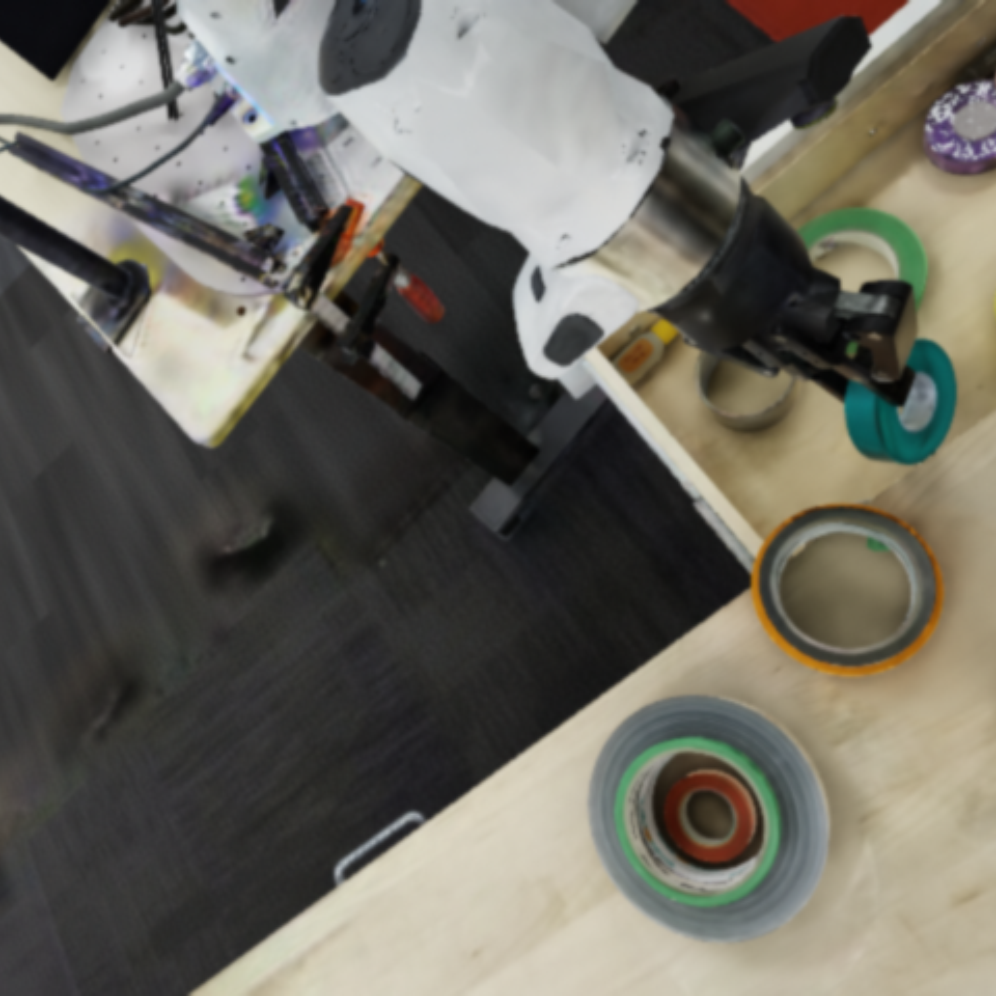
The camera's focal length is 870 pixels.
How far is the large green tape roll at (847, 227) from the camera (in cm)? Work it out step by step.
Actual span ≈ 10.2 cm
Edge pixels: (813, 219), (927, 273)
Span in the image = √((927 - 813)² + (273 - 219)²) = 126 px
Depth = focal length · actual span / span in the image = 870 · 10.2 / 126 = 70.4 cm
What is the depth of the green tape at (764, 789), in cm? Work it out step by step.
Actual span ≈ 9.4 cm
Edge pixels: (641, 877), (755, 763)
Span in the image = √((755 - 641)² + (877 - 763)²) = 161 px
Depth = focal length · actual span / span in the image = 870 · 9.4 / 161 = 50.8 cm
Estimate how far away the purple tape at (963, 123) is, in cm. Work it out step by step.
Actual span ≈ 7.8 cm
Edge pixels: (977, 78), (977, 173)
Span in the image = 173 - 78 = 95 px
Depth = focal length · actual span / span in the image = 870 · 7.8 / 95 = 71.4 cm
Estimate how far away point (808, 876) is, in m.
0.49
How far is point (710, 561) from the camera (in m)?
1.44
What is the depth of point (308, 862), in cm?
164.0
